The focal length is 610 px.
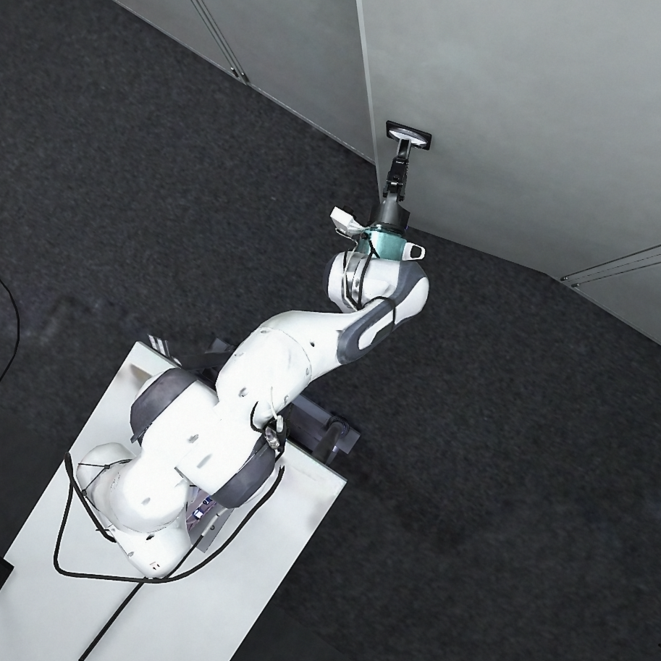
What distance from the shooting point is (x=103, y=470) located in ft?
3.316

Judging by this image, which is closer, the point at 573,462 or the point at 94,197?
the point at 573,462

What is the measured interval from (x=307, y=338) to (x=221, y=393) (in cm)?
14.2

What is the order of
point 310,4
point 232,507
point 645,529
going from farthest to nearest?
1. point 645,529
2. point 310,4
3. point 232,507

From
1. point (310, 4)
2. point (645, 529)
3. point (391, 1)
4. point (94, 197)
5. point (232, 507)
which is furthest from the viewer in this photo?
point (94, 197)

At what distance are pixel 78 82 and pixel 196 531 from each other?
172.9 cm

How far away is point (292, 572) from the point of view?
2174mm

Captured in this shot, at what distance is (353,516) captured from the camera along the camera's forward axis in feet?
7.060

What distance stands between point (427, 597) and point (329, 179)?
1505mm

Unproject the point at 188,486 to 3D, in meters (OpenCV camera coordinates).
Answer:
(-0.197, 0.218, 0.847)

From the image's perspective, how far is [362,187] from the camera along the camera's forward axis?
215.2 cm

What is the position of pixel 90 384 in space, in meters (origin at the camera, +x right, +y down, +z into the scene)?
(-0.886, 0.201, 2.255)

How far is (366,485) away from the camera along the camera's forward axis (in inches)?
84.54

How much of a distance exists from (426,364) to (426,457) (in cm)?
32.3

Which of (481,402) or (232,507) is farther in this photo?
(481,402)

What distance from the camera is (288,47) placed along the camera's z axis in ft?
5.060

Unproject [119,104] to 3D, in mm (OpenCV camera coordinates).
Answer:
(-773, -825, 2246)

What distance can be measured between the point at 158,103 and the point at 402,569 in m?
1.877

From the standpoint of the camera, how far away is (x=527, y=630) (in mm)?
2088

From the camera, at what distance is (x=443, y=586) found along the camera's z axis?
2118 millimetres

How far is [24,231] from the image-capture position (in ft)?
7.492

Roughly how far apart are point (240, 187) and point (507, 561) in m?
1.606

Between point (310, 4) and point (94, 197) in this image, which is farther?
point (94, 197)
